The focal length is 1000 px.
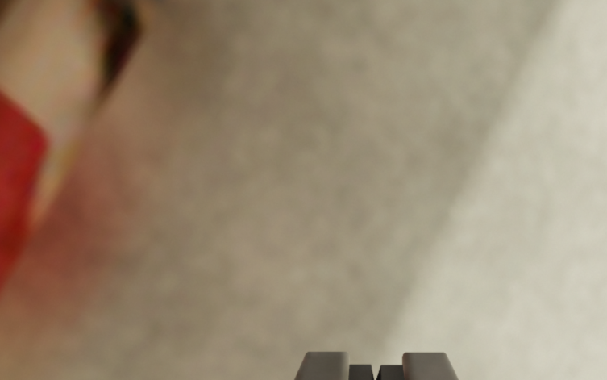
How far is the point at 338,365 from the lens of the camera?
0.086m

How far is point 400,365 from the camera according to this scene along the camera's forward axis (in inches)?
3.47

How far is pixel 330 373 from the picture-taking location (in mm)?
84

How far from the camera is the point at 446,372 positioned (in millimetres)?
83

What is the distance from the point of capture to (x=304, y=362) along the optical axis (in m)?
0.087

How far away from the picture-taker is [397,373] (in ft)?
0.282

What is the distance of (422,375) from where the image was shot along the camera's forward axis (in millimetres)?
83

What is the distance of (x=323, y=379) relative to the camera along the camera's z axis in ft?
0.269
